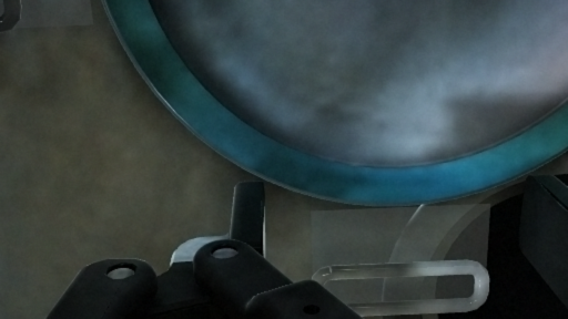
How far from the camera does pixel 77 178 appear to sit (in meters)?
0.177

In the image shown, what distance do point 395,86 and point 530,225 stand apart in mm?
50

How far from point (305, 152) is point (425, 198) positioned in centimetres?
3.4

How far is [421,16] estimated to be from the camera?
0.148 m

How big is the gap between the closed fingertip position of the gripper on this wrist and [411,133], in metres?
0.021

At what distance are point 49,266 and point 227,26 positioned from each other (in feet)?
0.311

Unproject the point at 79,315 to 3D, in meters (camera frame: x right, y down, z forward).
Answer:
(-0.032, 0.024, 0.095)

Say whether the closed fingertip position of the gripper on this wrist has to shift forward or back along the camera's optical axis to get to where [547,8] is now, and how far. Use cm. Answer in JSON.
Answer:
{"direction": "back", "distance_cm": 2.0}

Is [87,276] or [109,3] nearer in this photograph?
[87,276]

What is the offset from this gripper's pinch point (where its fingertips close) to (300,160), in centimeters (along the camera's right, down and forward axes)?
(-2.5, -1.2, -1.2)

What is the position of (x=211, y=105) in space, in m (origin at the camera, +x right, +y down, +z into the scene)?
(-0.018, -0.013, 0.151)

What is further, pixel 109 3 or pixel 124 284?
pixel 109 3

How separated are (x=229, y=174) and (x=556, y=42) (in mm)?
94

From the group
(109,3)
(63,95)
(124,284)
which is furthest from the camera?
(63,95)

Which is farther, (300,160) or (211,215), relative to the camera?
(211,215)

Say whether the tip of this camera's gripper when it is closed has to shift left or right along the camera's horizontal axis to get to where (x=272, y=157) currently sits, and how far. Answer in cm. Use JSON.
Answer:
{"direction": "left", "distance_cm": 3.2}

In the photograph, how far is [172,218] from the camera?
18.1 centimetres

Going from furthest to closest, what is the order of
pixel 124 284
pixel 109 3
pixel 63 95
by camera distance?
1. pixel 63 95
2. pixel 109 3
3. pixel 124 284

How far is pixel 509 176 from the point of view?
15.8cm

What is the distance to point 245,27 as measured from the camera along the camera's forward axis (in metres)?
0.149

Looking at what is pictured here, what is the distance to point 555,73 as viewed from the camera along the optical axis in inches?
6.03

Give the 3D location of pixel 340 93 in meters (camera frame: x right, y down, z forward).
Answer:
(0.014, -0.017, 0.154)

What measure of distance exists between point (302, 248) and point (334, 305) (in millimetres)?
97

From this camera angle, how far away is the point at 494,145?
159 millimetres

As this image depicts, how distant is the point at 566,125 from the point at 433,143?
33 mm

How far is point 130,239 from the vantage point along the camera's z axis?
0.183m

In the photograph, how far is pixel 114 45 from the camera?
165 mm
